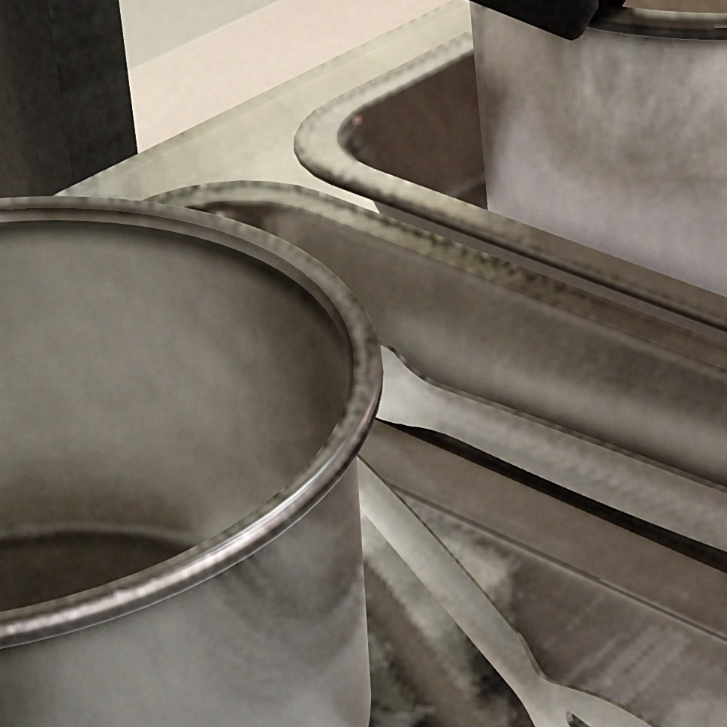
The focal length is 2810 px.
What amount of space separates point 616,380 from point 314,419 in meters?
0.095

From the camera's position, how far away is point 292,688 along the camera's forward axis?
567 mm

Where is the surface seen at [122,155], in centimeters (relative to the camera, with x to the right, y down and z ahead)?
(-12.7, -10.9, 147.8)

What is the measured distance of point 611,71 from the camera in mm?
720

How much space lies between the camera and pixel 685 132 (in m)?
0.718

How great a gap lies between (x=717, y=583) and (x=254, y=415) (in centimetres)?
11.7

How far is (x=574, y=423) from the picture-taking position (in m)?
0.703

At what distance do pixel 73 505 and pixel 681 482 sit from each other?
0.494 feet

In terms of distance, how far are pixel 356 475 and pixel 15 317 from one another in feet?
0.384

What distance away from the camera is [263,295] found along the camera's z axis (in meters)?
0.634

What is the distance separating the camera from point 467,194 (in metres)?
0.841

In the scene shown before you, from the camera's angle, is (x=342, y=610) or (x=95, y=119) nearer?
(x=342, y=610)

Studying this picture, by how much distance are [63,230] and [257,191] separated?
124mm

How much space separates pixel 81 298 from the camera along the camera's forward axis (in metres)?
0.663

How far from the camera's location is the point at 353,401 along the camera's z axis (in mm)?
566

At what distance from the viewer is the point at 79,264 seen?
65.9 cm

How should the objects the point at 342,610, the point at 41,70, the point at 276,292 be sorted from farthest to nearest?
the point at 41,70, the point at 276,292, the point at 342,610

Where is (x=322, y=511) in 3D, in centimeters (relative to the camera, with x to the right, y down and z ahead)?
(-0.8, 2.9, 56.2)

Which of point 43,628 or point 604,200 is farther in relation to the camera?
point 604,200

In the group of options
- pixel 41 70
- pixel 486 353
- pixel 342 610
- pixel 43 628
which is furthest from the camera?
pixel 41 70

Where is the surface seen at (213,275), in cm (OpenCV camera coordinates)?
(-3.4, -2.0, 64.3)

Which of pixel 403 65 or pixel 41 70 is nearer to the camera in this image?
pixel 403 65

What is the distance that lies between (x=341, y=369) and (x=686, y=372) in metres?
0.111
